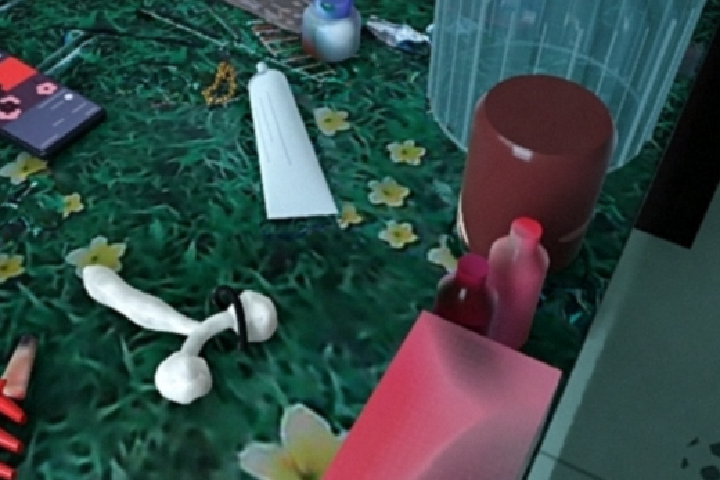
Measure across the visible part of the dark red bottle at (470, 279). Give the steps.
True span ≈ 4.2 cm
Edges: (459, 325), (477, 254)
Span in the image = sqrt((477 - 459)^2 + (325 - 254)^2) = 73 px
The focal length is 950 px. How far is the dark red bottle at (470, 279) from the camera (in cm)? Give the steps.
Distance from the camera = focal length * true span / span in the image = 950 * 4.2 / 73 = 54.7 cm
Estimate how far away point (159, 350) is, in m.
0.607
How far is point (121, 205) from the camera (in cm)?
70.2
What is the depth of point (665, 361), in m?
1.530
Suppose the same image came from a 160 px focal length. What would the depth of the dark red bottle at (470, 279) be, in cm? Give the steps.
Distance from the camera = focal length * true span / span in the image = 160 * 4.2 / 73 = 9.2 cm
